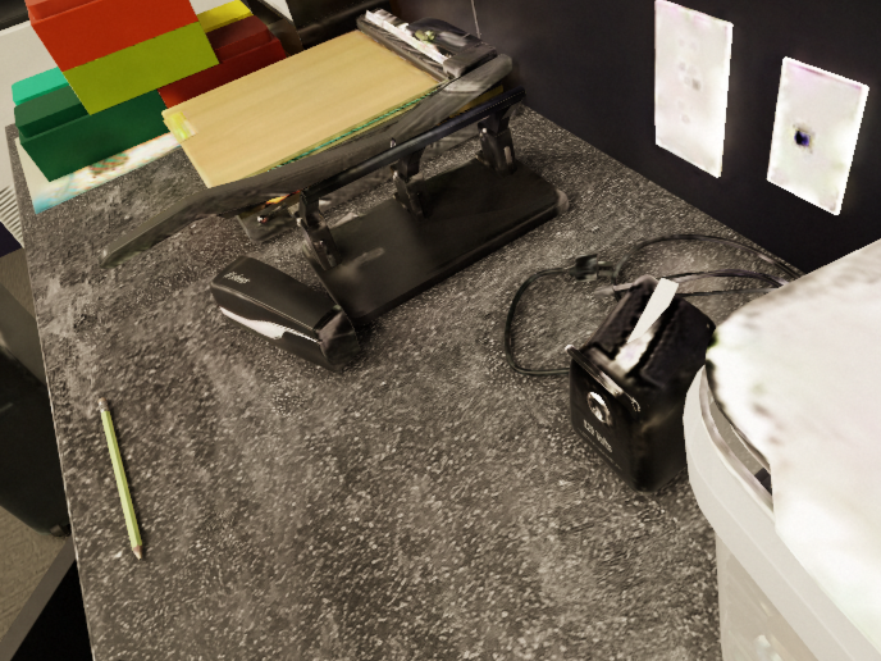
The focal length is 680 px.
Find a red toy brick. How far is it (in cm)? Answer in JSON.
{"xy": [78, 16], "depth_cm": 87.3}
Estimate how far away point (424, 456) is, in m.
0.531
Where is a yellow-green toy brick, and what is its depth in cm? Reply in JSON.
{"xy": [172, 59], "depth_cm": 95.7}
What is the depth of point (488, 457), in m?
0.520
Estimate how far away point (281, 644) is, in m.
0.446
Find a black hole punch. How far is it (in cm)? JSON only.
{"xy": [498, 206], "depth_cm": 71.9}
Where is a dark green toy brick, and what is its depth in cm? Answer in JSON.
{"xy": [55, 141], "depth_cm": 93.6}
